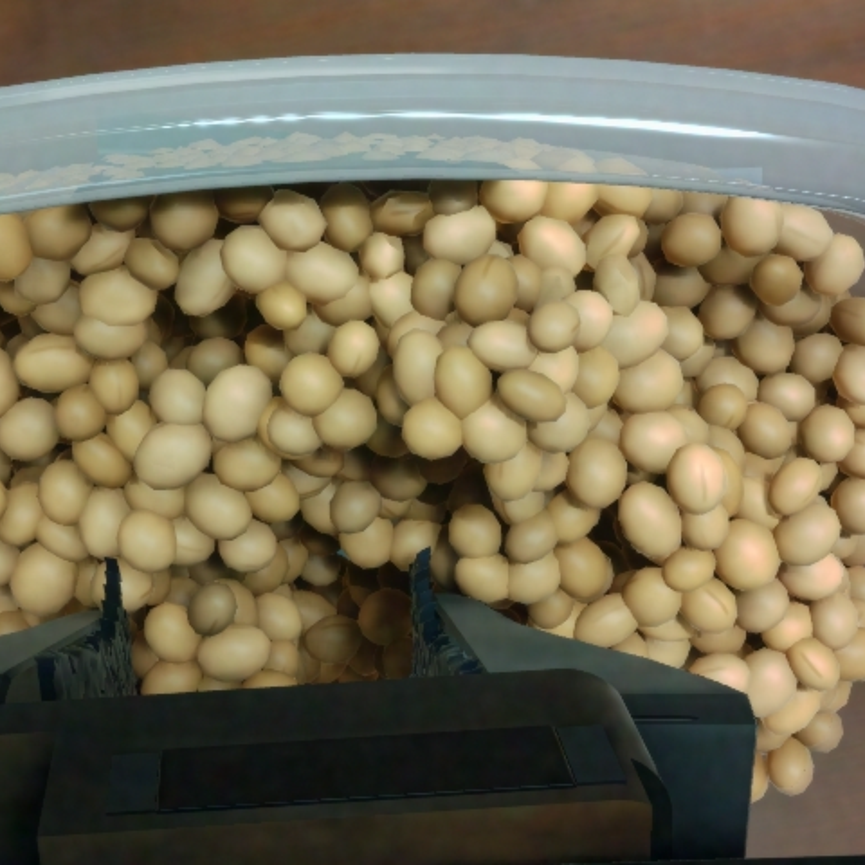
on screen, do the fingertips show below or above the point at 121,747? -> above
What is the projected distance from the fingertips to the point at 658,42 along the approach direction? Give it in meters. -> 0.042 m
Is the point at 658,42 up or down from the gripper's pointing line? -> up
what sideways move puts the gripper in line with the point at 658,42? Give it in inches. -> right 2.1 in
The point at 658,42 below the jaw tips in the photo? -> no
